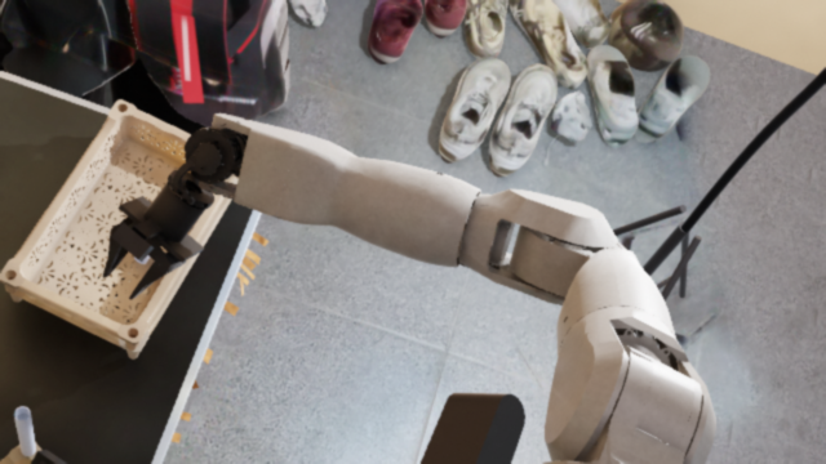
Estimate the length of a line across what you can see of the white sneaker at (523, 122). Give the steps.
Real size ≈ 9.7 cm
Edges: (500, 112), (540, 130)
Apparent size = √((540 - 500)² + (130 - 112)²) = 44 px
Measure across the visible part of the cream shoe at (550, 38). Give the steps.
Real size ≈ 9.1 cm
Edges: (537, 48), (569, 27)
Apparent size = √((569 - 537)² + (48 - 27)²) = 38 px
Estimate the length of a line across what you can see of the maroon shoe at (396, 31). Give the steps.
Real size ≈ 9.3 cm
Edges: (371, 26), (411, 35)
Apparent size = √((411 - 371)² + (35 - 26)²) = 41 px
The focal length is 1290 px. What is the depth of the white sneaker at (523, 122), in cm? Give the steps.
Distance from the camera = focal length · real size / apparent size = 1290 · 9.7 / 44 = 284.4 cm
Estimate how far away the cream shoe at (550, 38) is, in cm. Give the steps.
Distance from the camera = focal length · real size / apparent size = 1290 · 9.1 / 38 = 308.9 cm
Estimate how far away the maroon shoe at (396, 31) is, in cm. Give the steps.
Distance from the camera = focal length · real size / apparent size = 1290 · 9.3 / 41 = 292.6 cm
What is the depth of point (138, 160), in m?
1.829
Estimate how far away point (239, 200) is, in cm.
151.7
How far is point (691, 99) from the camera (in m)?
3.020
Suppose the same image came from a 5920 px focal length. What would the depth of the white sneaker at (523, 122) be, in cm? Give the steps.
Distance from the camera = focal length · real size / apparent size = 5920 · 9.7 / 44 = 1305.1 cm
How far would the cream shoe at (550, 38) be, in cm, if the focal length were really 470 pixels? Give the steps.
Distance from the camera = focal length · real size / apparent size = 470 · 9.1 / 38 = 112.6 cm
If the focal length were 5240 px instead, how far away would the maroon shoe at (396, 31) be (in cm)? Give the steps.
Distance from the camera = focal length · real size / apparent size = 5240 · 9.3 / 41 = 1188.6 cm
